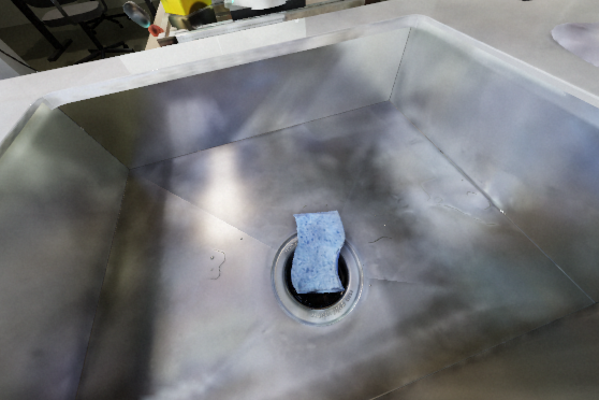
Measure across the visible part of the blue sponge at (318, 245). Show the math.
Physical span ~ 10.2 cm
Opposite edges: (317, 292), (319, 213)
Span in pixels = sqrt((319 - 317)**2 + (292 - 213)**2) = 79 px
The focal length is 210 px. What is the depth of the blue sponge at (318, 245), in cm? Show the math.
Depth = focal length * physical span / span in pixels = 210 * 10.2 / 79 = 27.1 cm
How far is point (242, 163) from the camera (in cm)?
39.8
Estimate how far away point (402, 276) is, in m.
0.272
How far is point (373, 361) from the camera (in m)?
0.220
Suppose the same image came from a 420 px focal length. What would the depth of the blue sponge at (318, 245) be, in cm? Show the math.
Depth = focal length * physical span / span in pixels = 420 * 10.2 / 79 = 54.2 cm
